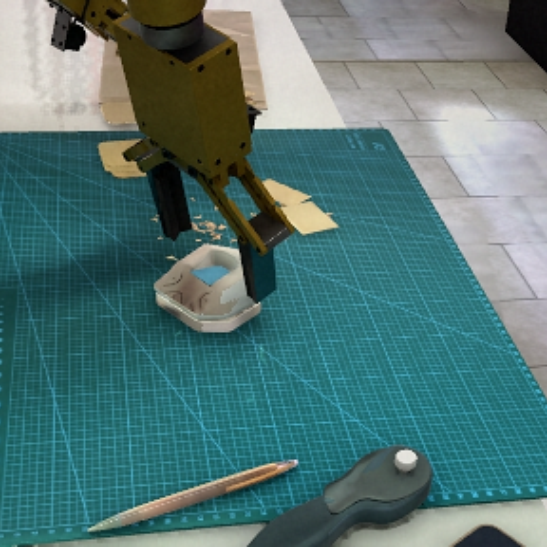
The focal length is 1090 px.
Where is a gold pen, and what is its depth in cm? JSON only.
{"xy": [204, 494], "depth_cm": 69.0}
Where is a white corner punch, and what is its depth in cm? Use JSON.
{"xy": [215, 272], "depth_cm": 88.0}
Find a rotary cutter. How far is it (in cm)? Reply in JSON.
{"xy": [388, 498], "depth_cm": 68.3}
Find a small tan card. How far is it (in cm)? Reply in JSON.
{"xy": [306, 223], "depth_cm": 101.8}
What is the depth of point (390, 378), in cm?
82.4
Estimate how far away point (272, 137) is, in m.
1.184
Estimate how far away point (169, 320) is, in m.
0.867
